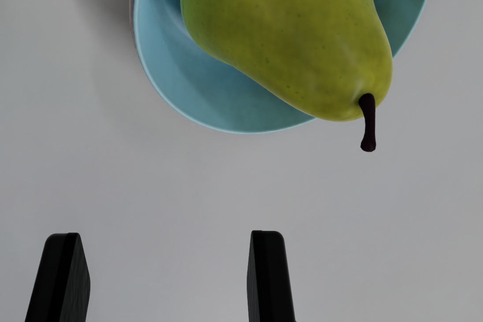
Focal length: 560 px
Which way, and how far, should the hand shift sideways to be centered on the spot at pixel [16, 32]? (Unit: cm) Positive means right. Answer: -7.2
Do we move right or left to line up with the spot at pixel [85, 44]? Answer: left
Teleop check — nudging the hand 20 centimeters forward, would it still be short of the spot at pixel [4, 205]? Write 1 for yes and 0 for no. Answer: 0
